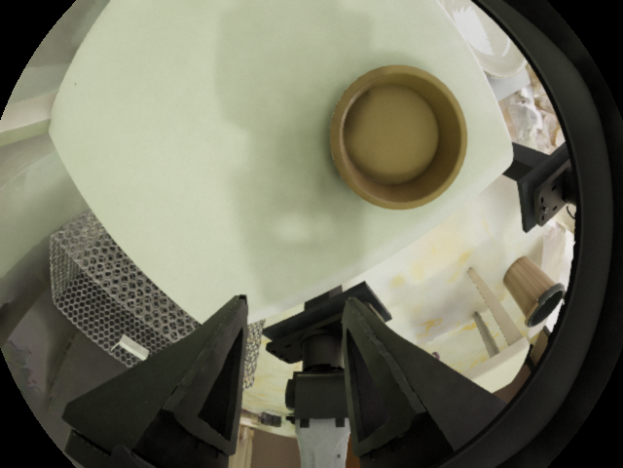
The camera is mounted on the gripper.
Please determine how far apart the round wood-grain container located at column 521, row 283 and the mesh container located at column 128, row 341 are.
About 141 cm apart.
Which one is more distant from the lens: the mesh container located at column 128, row 341 or the point at column 533, row 162?
The mesh container located at column 128, row 341 lies farther out.
Compare the round wood-grain container located at column 521, row 283 with the bowl located at column 422, row 150: which one is closer to the camera?
Closer: the bowl
